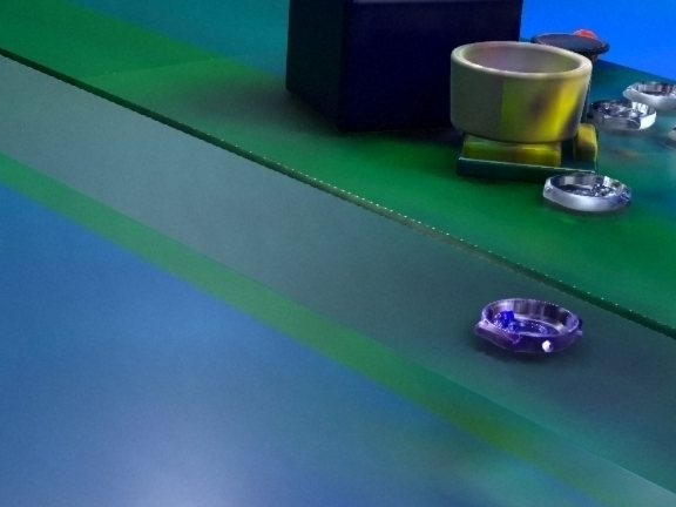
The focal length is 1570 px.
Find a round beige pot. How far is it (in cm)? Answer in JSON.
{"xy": [484, 102], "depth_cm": 92.3}
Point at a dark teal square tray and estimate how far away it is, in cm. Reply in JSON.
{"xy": [512, 161], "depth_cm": 92.9}
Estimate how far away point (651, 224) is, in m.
0.88
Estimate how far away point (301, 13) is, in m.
1.05
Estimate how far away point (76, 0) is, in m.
1.34
